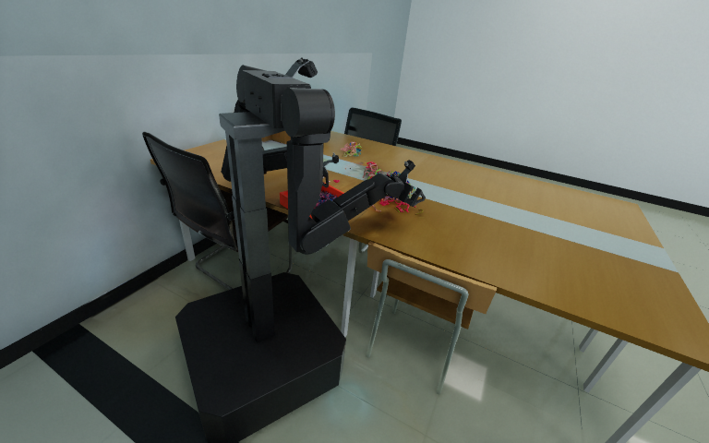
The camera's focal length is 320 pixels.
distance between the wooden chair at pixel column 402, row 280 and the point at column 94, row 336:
1.56 metres
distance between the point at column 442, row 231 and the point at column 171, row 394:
1.36 metres
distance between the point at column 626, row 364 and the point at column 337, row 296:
1.63 metres
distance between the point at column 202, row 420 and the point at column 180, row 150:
1.06 metres
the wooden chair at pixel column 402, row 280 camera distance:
1.23 metres
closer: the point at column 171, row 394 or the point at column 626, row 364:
the point at column 171, row 394
